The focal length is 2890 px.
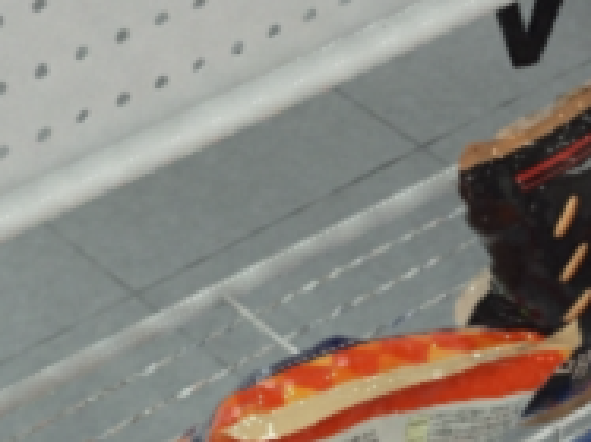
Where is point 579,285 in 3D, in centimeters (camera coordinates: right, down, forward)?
(12.8, 2.9, 130.6)

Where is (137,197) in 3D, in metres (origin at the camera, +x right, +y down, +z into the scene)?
(-0.165, -0.025, 3.014)

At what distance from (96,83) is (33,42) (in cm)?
3.6

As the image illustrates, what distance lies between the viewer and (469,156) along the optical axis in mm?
1267

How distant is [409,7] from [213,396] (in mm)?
1750

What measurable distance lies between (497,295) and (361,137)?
5.837ft

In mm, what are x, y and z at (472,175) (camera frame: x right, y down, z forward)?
(77, -20, 1270)

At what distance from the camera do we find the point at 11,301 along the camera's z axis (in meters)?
2.87

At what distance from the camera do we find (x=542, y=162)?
128.0cm

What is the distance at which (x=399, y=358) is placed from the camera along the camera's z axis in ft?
3.94

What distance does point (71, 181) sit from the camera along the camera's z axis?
95.7cm

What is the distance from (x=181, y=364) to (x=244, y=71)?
1821mm

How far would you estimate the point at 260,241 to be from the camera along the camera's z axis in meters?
2.96

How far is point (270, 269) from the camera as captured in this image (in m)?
1.49

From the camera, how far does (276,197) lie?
3.02 metres

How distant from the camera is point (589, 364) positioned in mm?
1346
